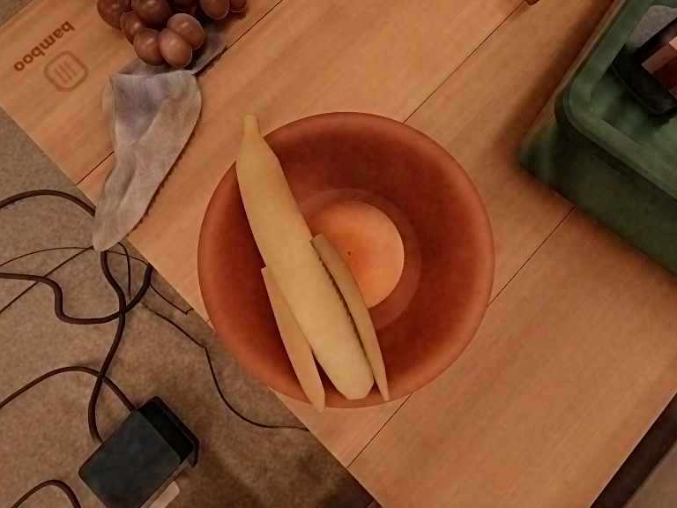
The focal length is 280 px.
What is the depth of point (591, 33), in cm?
24.7
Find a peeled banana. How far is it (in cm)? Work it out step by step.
Pixel: (264, 190)
Endpoints: (255, 116), (349, 399)
Size in the image = √((349 − 255)² + (399 − 116)²) = 298 px
True size ≈ 15.4 cm
Depth = focal length × true size ÷ size in the image = 280 × 15.4 ÷ 298 = 14.5 cm
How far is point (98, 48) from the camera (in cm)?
23.6
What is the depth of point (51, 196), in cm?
67.7
